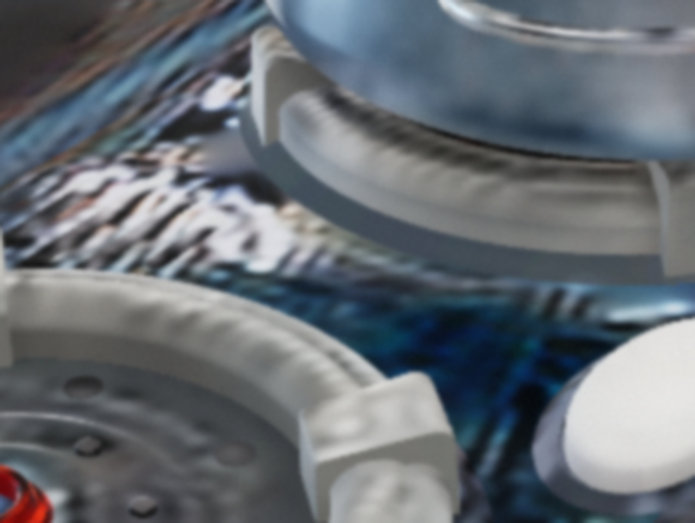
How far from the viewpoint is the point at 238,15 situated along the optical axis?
299 millimetres

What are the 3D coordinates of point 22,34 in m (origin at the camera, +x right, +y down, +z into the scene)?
(-0.043, -0.030, 0.293)

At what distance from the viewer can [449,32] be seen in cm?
23.0

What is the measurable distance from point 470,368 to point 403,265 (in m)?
0.022

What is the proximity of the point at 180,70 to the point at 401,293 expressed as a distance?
6.3 centimetres

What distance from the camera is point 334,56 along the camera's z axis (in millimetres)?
243

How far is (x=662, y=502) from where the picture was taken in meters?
0.204

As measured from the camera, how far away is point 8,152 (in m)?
0.266

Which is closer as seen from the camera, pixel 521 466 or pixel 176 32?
pixel 521 466

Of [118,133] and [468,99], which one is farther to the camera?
[118,133]

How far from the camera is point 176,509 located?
200 mm

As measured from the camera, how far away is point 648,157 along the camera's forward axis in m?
0.232

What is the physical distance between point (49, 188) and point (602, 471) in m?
0.086

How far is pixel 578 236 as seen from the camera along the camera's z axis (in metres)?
0.241

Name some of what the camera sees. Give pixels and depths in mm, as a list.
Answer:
- white stove button (689,401): 212 mm

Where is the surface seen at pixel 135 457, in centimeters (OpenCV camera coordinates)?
(-2.0, 1.8, 20.8)

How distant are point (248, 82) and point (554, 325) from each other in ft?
0.227

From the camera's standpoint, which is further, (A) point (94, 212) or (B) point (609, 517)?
(A) point (94, 212)
